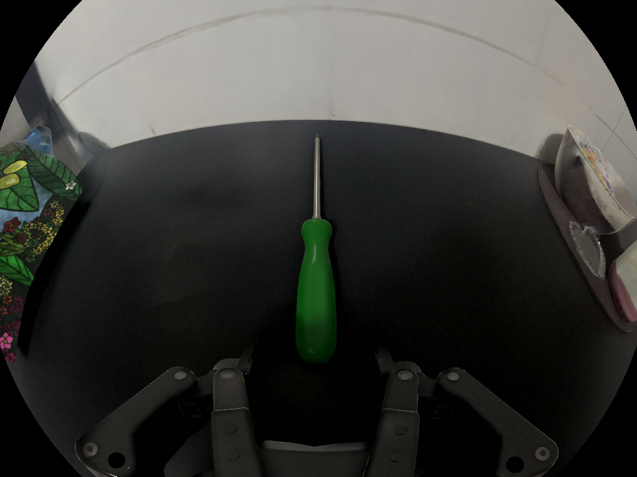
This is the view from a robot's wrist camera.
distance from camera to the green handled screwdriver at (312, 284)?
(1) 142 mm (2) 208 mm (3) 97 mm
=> 1
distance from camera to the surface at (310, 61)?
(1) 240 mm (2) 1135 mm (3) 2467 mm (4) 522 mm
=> 1
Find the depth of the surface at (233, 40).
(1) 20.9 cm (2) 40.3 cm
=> 1
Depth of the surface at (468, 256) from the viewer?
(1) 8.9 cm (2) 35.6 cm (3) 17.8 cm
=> 3
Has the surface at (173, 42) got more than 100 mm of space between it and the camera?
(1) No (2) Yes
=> 2
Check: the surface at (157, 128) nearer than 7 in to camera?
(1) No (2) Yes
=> 1
